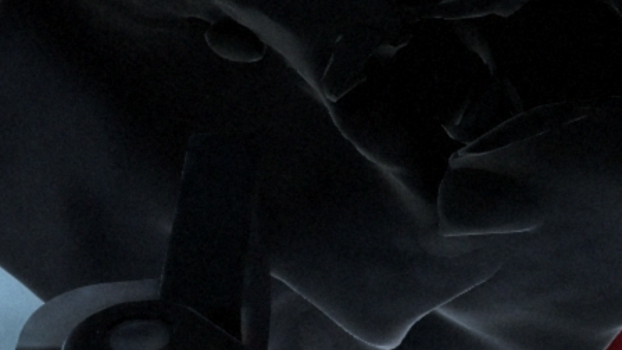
> What's the range from the camera to the spot at 174,11? Tell me briefly.
Around 0.231 m.
> Which object, the spot at 279,31 or the spot at 22,265, has more distance to the camera? Tell me briefly.
the spot at 22,265
> Can you tell me whether the spot at 276,77 or the spot at 493,120 is closer to the camera? Tell me briefly.
The spot at 493,120 is closer.
> From the spot at 524,167, how far is the spot at 279,31? Tell me briefly.
Approximately 0.039 m.
> What's the spatial distance between the spot at 22,265 and the spot at 493,120? Tell me briefly.
The distance is about 0.102 m.
> Which of these two is further from the camera: the spot at 524,167, the spot at 21,228? Tell me briefly.
The spot at 21,228 is further.
